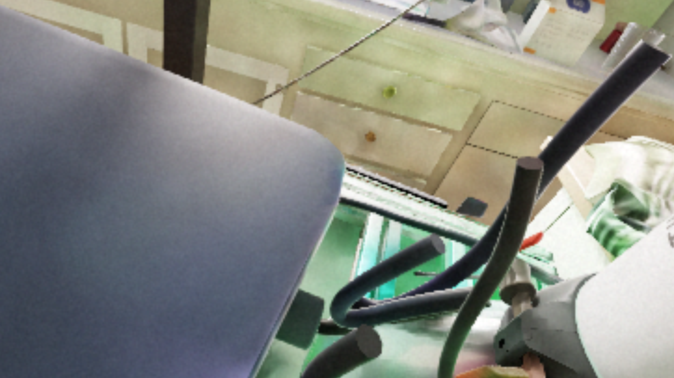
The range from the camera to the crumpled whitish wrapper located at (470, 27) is 101.8 cm.
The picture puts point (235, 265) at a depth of 18.5 cm.
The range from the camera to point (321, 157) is 27.1 cm.
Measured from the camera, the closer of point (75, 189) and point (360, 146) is point (75, 189).
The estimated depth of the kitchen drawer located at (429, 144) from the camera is 116.0 cm.
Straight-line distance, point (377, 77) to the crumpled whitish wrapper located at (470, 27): 25.7 cm.
